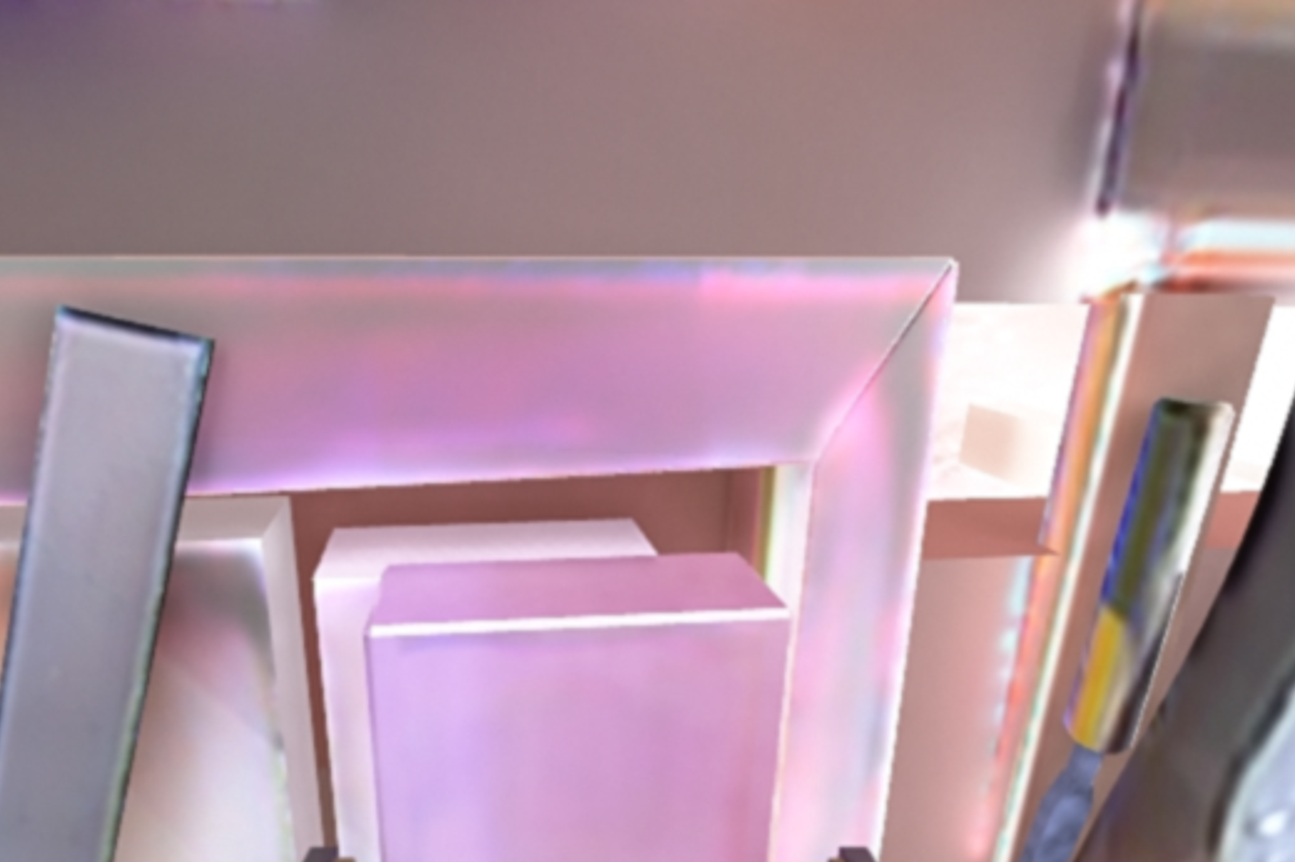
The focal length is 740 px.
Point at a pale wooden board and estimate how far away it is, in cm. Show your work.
Pixel: (621, 788)
Edge pixels: (374, 766), (778, 766)
Size in the image = 778 - 374 = 404 px
Physical size: about 6.8 cm
Depth = focal length * physical size / size in the image = 740 * 6.8 / 404 = 12.5 cm
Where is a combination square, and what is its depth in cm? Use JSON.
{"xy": [133, 452], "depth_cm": 12.2}
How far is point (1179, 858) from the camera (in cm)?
27.8
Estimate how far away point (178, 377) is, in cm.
12.0
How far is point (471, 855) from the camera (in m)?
0.126
